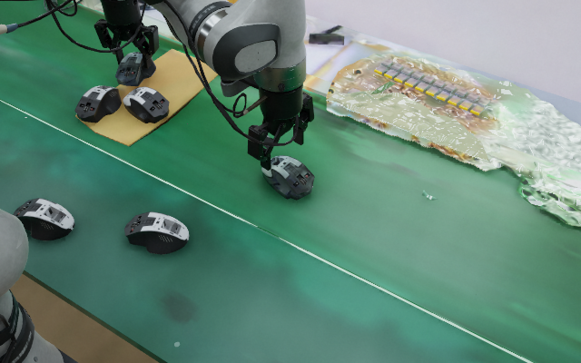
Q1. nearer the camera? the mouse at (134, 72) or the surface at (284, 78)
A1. surface at (284, 78)

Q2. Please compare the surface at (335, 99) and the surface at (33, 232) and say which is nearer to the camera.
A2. surface at (33, 232)

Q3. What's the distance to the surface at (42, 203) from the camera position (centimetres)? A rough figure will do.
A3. 112

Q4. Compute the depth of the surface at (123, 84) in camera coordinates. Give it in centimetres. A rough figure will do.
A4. 137

